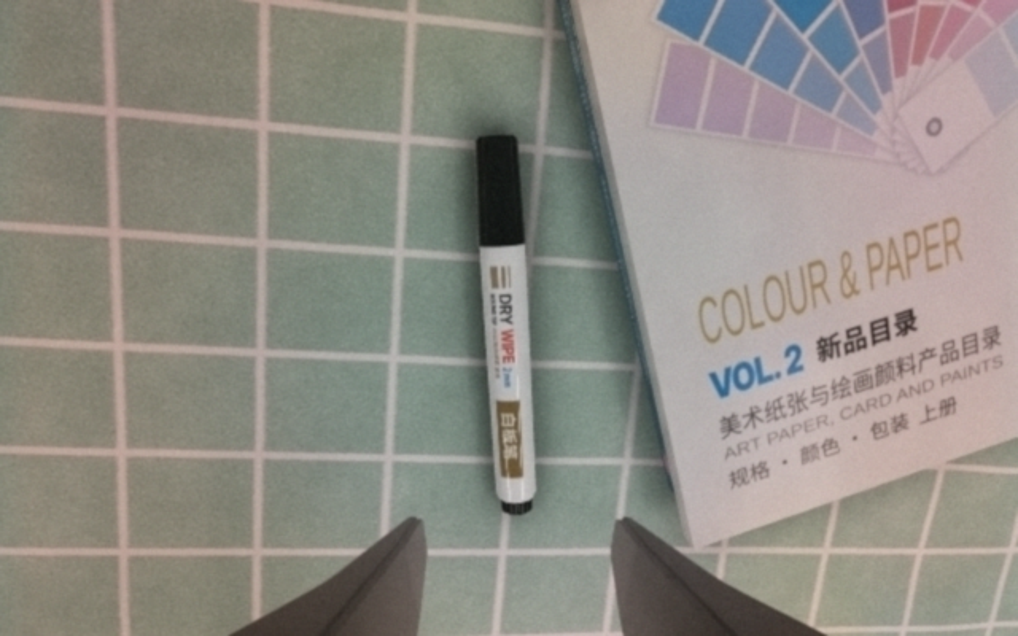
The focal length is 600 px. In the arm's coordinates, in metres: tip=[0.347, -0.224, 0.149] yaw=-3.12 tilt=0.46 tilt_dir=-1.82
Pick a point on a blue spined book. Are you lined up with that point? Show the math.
Blue spined book: pixel (617, 244)
Where the gripper would land: (474, 371)
Gap right in the picture ≈ 0.052 m
Gap up in the picture ≈ 0.047 m
Picture right, in the arm's axes = (cos(yaw), sin(yaw)) = (cos(-3.12), sin(-3.12)) = (-1.000, -0.022)
Picture up, in the arm's axes = (-sin(yaw), cos(yaw)) = (0.022, -1.000)
Move = gap right × picture right + gap up × picture up = 0.052 × (-1.000, -0.022) + 0.047 × (0.022, -1.000) = (-0.051, -0.048) m
New position = tip + move = (0.347, -0.224) + (-0.051, -0.048) = (0.296, -0.272) m
Distance to move = √((-0.051)² + (-0.048)²) = 0.070 m
Lined up (within 0.02 m)? 0.070 ≥ 0.02, so no
